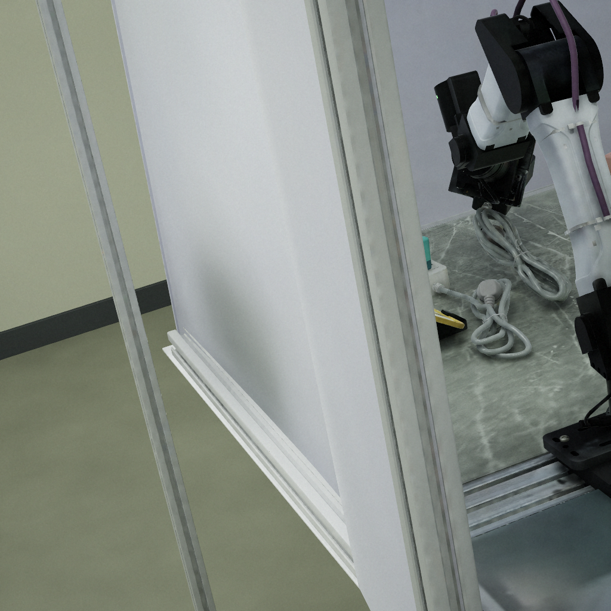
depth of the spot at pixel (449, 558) About 3.3 feet.
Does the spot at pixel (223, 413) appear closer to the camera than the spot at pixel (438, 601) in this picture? No.
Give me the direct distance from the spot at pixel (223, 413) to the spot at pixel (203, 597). About 1.8 feet.
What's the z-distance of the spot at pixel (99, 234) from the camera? About 6.3 feet.
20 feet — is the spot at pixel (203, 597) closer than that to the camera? Yes.
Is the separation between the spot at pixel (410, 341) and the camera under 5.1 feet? Yes.
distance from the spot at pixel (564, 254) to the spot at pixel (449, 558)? About 3.1 feet.
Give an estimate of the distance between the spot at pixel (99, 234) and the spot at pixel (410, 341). About 3.5 feet.
